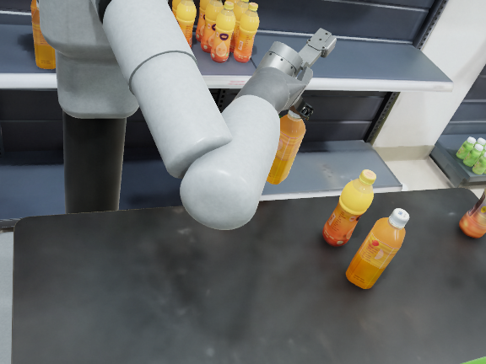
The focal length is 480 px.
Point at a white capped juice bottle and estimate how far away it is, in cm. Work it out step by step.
Location: (386, 239)
Opposite edges: (362, 244), (389, 261)
Span in pixels = sqrt((389 - 362)**2 + (261 - 244)**2) = 32 px
Real span ~ 6.3 cm
Distance = focal length * real span / span in pixels = 480 * 6.3 / 32 = 94.5 cm
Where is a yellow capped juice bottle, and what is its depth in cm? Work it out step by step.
Location: (353, 210)
Opposite edges: (336, 207), (358, 219)
Span in pixels = sqrt((358 - 336)**2 + (219 - 207)**2) = 25 px
Real span ~ 5.3 cm
Distance = focal length * real span / span in pixels = 480 * 5.3 / 25 = 101.8 cm
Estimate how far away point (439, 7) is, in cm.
204.6
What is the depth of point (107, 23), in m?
0.594
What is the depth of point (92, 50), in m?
0.786
